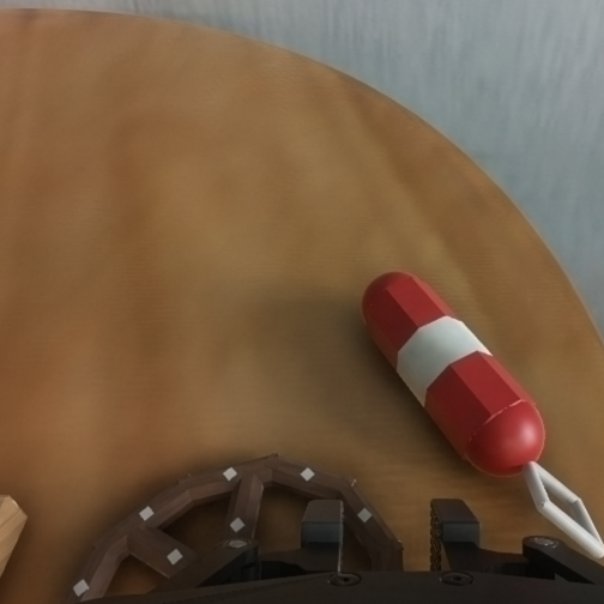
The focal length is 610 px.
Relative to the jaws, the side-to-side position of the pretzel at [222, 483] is 4.0 centimetres left.
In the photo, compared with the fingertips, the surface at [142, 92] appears higher.
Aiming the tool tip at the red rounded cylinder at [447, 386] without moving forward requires 1.7 centimetres right and 3.3 centimetres up.
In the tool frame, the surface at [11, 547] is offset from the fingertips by 8.9 centimetres left, 0.4 centimetres down and 0.9 centimetres forward.
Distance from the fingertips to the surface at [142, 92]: 25.6 centimetres.
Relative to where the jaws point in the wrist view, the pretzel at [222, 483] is 0.9 centimetres up.
